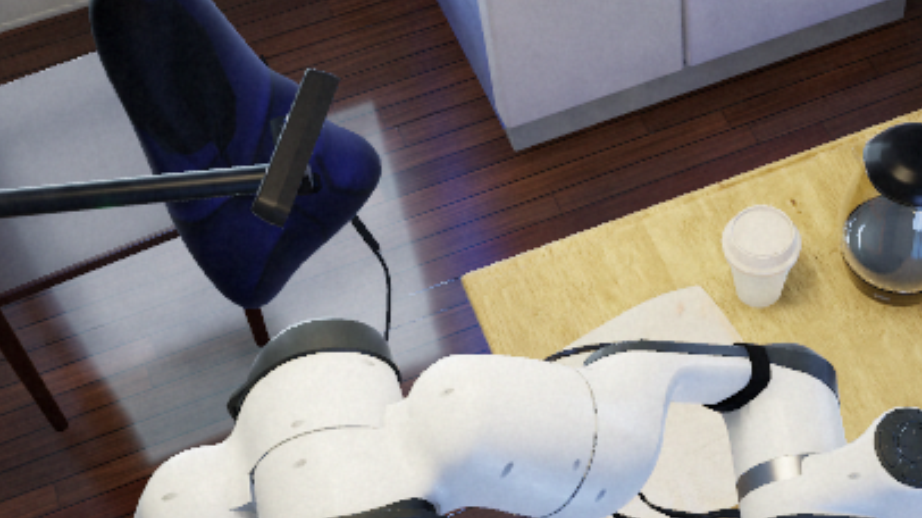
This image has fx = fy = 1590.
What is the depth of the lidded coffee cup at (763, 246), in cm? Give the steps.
Actual size ≈ 8.6 cm
Edges: (735, 218), (787, 269)
Apparent size = √((787 − 735)² + (269 − 218)²) = 73 px
Distance = focal length × actual size ÷ apparent size = 1590 × 8.6 ÷ 73 = 187.3 cm
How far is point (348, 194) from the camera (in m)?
2.48
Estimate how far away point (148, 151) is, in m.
2.20
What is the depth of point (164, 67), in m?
2.12
